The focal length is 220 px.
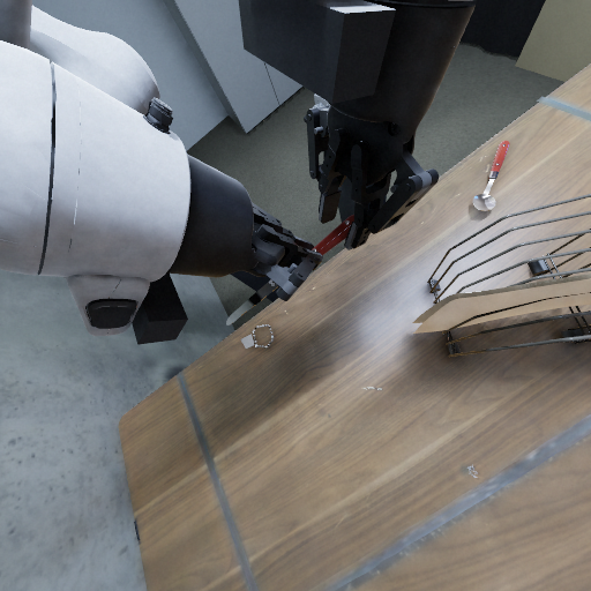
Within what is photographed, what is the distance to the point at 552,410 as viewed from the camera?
33.6 centimetres

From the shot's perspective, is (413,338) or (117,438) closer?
(413,338)

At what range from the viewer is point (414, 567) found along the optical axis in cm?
33.3

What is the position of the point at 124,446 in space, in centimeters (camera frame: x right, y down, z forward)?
(-42.9, 37.7, 55.5)

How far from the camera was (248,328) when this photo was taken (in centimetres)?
54.2

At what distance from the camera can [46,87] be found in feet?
0.239

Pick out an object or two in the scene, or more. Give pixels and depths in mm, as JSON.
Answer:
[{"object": "dark wire rack", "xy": [537, 264], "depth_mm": 383}, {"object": "cream sheet", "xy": [447, 318], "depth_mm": 284}, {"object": "red handled utensil", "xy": [479, 203], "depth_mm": 451}]

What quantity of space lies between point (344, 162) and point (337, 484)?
19.46 inches

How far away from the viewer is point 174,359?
896 millimetres

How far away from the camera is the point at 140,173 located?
0.092m

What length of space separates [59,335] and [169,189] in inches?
30.72

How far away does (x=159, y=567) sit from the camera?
445mm

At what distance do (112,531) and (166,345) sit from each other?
55.4cm

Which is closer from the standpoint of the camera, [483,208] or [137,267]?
[137,267]

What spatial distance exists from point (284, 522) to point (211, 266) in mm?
502

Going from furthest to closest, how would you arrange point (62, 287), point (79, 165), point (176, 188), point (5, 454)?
point (62, 287), point (5, 454), point (176, 188), point (79, 165)

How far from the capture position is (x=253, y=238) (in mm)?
170

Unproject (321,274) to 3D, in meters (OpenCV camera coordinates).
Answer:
(0.061, -0.050, 0.523)
